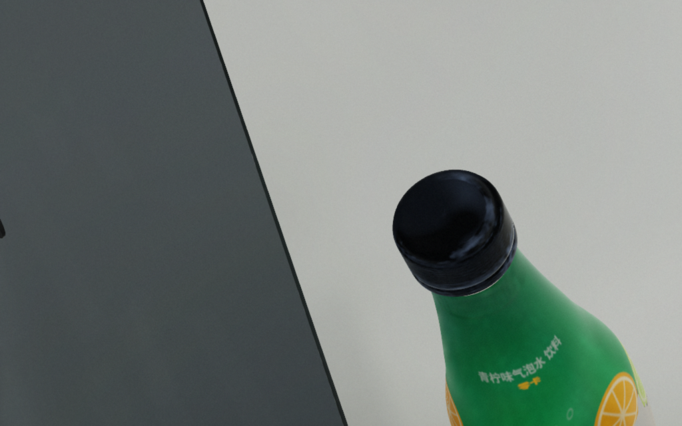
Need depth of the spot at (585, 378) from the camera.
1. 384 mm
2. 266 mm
1
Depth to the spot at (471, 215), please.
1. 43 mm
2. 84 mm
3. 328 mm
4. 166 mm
3
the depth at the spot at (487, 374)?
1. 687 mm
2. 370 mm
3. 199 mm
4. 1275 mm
2
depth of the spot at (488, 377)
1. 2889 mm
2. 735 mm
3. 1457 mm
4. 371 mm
4
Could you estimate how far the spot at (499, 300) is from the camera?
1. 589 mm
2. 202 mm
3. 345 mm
3
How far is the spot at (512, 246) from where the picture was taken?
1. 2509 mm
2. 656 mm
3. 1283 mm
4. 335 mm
4
